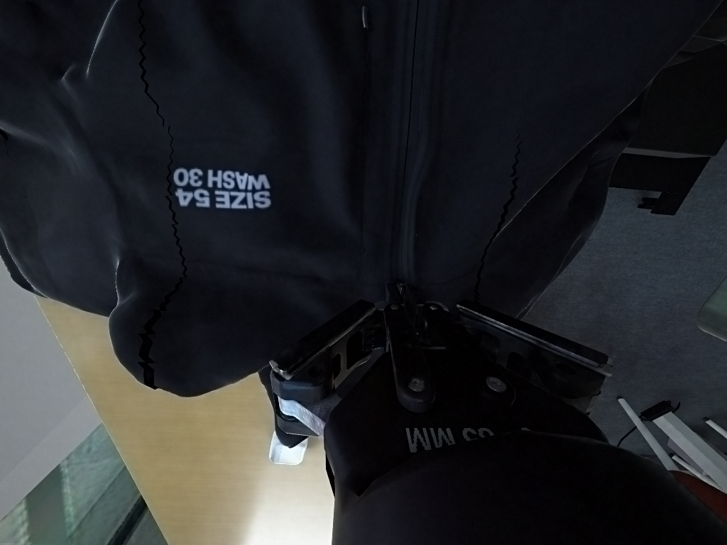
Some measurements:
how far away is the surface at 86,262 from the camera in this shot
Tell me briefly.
Maybe 161 millimetres.
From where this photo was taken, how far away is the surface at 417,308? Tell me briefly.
135 millimetres or so.
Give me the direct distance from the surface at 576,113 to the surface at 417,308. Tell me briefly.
Around 143 millimetres, point to point.
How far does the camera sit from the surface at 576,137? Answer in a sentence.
It's roughly 130 millimetres from the lens.
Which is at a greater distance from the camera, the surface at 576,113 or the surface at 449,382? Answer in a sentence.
The surface at 576,113 lies farther out.
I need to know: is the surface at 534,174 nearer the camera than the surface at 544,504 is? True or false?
False.
